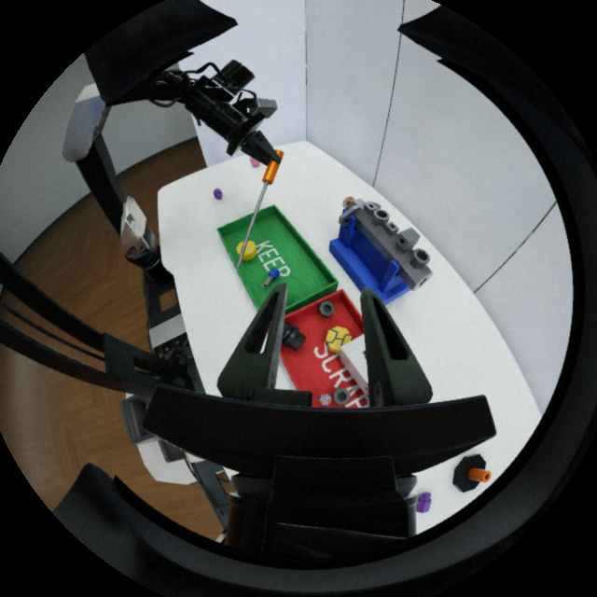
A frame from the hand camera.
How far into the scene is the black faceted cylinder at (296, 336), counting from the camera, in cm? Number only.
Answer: 33.6
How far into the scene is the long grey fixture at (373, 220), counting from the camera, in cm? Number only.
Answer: 33.2
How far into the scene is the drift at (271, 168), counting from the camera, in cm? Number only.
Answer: 34.8
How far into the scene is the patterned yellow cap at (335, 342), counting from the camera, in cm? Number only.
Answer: 33.5
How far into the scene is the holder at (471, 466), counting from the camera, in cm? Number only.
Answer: 22.8
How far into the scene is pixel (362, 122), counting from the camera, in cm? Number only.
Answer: 46.2
